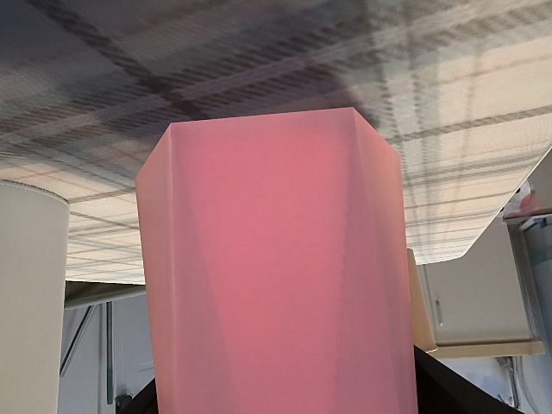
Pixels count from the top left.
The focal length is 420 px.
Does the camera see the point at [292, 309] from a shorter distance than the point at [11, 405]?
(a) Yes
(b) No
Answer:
(a)
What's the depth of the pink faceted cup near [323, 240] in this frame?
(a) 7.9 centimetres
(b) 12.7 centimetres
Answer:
(a)
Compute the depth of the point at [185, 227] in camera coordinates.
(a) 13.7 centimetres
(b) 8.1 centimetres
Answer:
(b)
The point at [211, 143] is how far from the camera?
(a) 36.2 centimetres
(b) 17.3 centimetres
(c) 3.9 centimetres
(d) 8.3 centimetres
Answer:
(d)
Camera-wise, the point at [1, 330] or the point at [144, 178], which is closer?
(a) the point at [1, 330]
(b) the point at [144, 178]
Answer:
(b)
